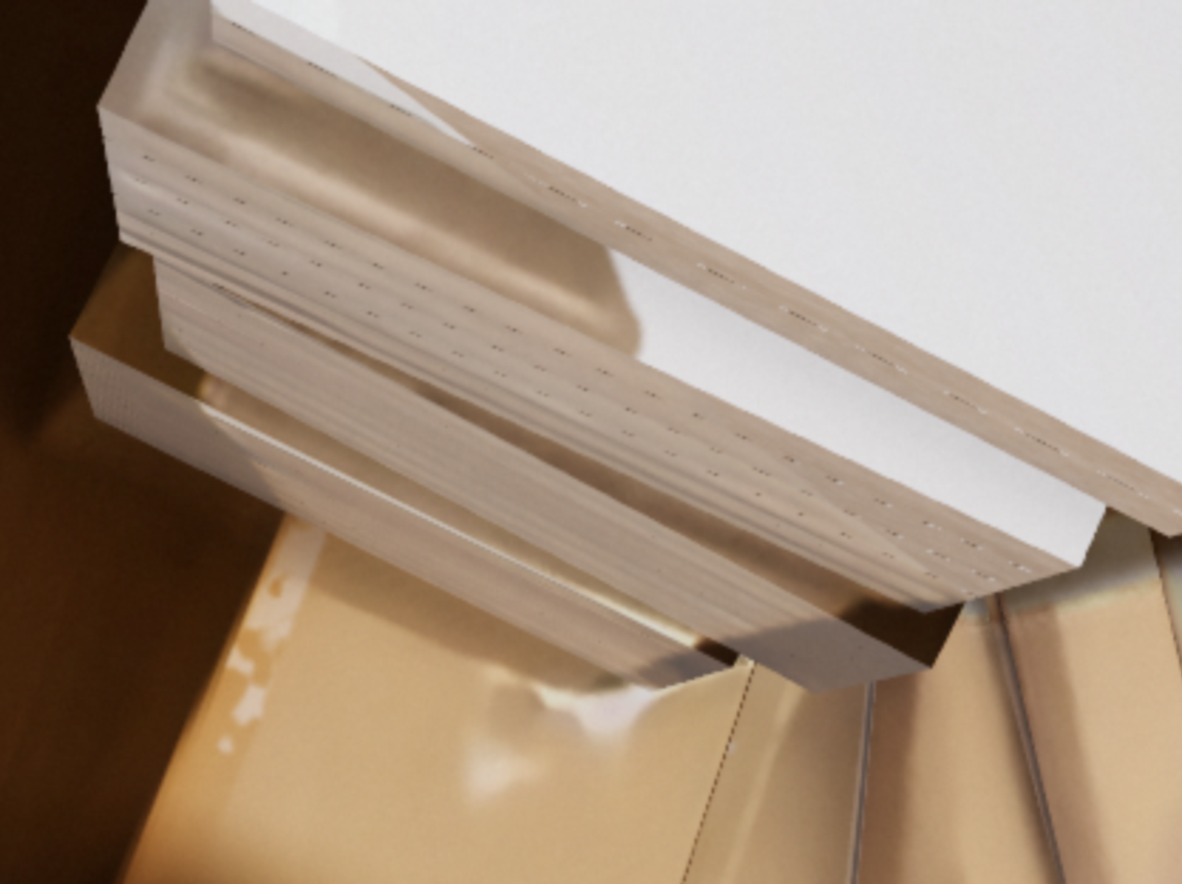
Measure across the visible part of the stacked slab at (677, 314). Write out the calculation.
True size ≈ 12.0 cm
Edge pixels: (122, 52), (1102, 516)
Apparent size = √((1102 - 122)² + (516 - 52)²) = 1084 px
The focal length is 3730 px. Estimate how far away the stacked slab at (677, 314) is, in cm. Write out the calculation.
Distance = focal length × true size / apparent size = 3730 × 12.0 / 1084 = 41.3 cm
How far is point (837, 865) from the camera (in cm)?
77.9
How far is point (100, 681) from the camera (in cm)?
71.9
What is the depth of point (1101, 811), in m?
0.750
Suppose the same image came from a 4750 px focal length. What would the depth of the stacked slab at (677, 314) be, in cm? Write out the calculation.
Distance = focal length × true size / apparent size = 4750 × 12.0 / 1084 = 52.6 cm
